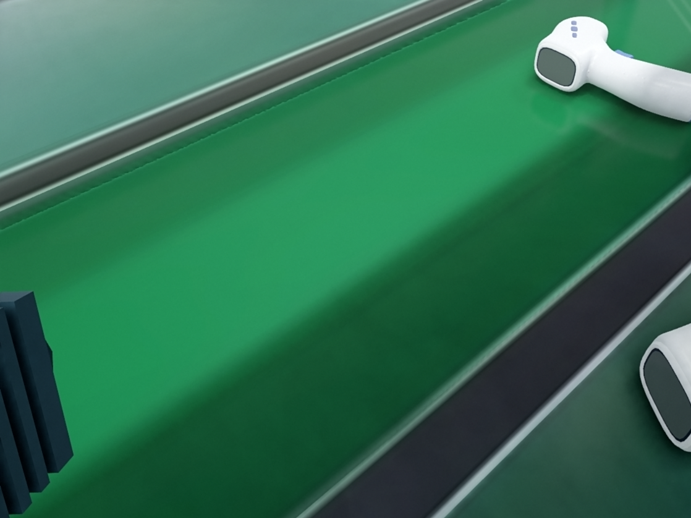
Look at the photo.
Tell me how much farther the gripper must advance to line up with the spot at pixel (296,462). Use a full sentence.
The approach-axis offset between the TCP and the spot at pixel (296,462) is 16.9 cm.
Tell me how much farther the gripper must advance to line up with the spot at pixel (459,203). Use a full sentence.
The approach-axis offset between the TCP and the spot at pixel (459,203) is 33.5 cm.
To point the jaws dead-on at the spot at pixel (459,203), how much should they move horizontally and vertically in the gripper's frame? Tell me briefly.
It's 5.3 cm to the right and 3.5 cm down.
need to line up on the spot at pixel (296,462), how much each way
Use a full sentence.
Before approaching the spot at pixel (296,462), the arm must first move 4.3 cm to the left and 13.2 cm down.
